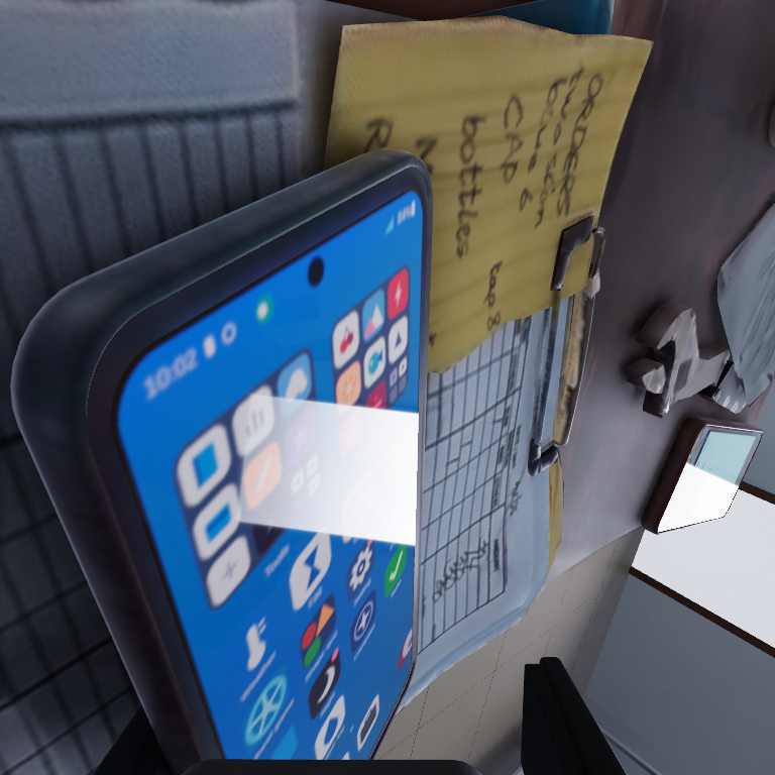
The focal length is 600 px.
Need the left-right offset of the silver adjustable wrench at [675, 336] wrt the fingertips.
right by 134 mm
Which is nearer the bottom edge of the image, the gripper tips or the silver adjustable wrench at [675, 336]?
the gripper tips
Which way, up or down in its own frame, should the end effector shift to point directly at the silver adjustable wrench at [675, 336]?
up
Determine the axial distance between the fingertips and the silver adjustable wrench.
163 mm
